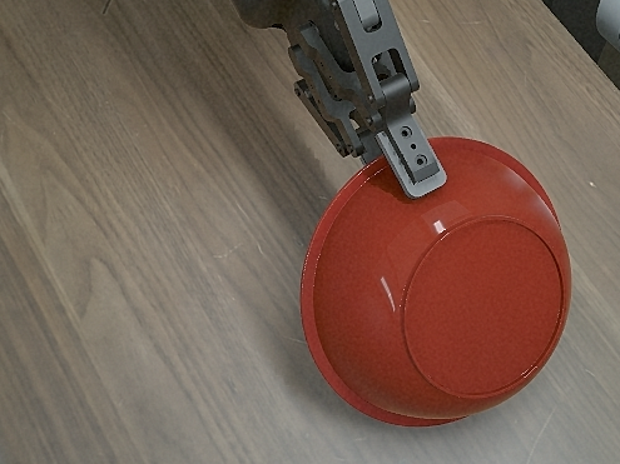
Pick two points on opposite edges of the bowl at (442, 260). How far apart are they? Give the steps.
Physical span ≈ 14.5 cm
Opposite edges: (303, 328), (563, 237)
Span in pixels = √((563 − 303)² + (328 − 237)²) = 275 px
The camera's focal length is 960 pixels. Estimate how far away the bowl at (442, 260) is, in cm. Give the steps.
Depth = focal length × physical span / span in pixels = 960 × 14.5 / 275 = 50.6 cm
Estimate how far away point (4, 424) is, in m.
0.53
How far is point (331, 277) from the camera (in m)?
0.49
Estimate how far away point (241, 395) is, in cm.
55.0
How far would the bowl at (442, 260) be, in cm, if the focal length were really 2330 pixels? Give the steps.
Depth = focal length × physical span / span in pixels = 2330 × 14.5 / 275 = 122.9 cm
